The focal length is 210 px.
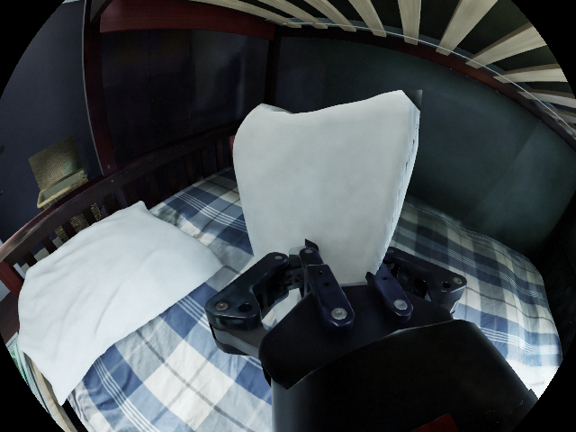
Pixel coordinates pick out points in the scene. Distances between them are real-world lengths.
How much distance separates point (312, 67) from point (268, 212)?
1.22m

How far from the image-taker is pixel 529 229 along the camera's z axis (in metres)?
0.71

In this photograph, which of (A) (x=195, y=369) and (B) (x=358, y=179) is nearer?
(B) (x=358, y=179)

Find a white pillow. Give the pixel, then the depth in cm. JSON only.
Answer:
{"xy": [300, 187], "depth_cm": 14.0}

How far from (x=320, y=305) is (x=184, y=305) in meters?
0.53

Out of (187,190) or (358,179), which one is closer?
(358,179)

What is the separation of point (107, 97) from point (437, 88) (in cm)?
198.6

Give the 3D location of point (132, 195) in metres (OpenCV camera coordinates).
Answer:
(-0.602, -0.078, 0.676)

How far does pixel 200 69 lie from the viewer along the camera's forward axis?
4.599 ft

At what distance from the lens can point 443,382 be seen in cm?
2.3

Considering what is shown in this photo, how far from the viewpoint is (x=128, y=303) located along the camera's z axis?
371 mm

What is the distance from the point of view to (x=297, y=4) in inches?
20.55

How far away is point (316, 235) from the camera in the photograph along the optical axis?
13.7 centimetres

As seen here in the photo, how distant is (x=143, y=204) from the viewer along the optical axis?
2.039 ft

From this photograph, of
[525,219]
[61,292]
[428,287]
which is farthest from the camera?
[525,219]

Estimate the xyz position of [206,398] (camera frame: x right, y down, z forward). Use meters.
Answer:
(-0.172, 0.384, 0.312)

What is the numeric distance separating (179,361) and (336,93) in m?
1.34

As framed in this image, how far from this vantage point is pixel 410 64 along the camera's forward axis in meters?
0.76
